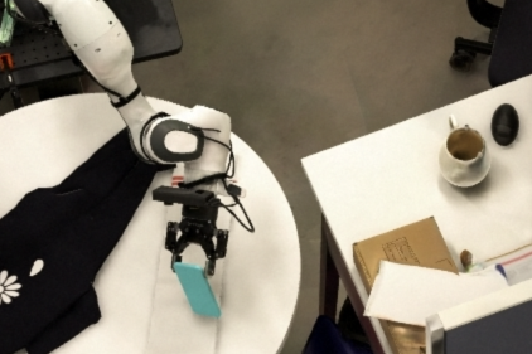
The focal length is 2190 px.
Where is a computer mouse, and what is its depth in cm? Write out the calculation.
Location: (507, 126)
Edges: (504, 103), (504, 145)
Span in pixels = 145 − 103 = 42 px
Actual span ≈ 9.6 cm
Distance from the camera = focal length × actual span ÷ span in pixels = 2190 × 9.6 ÷ 42 = 500.6 cm
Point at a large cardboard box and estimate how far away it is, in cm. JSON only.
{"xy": [425, 241], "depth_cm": 456.2}
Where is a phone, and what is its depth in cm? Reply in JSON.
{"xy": [194, 292], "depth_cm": 452.9}
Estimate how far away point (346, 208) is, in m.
4.710
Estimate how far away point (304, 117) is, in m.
5.718
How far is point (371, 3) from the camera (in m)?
5.886
